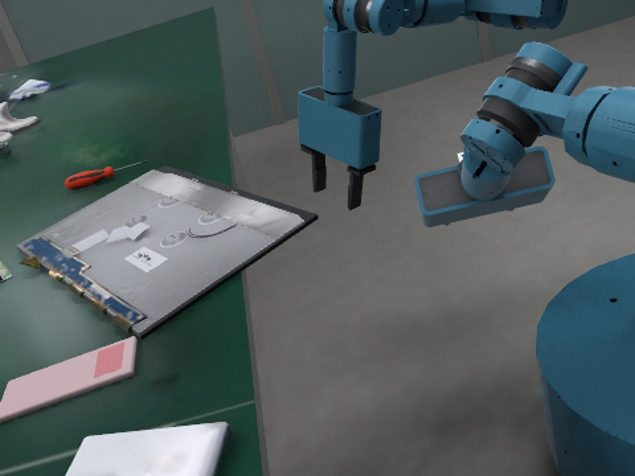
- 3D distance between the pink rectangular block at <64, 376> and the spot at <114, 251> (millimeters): 262
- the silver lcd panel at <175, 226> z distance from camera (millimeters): 1041
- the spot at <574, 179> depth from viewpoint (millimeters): 2376
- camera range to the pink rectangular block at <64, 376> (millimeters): 794
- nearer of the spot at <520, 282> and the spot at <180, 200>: spot at <180, 200>
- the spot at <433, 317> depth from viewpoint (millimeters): 1947
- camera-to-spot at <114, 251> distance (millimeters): 1021
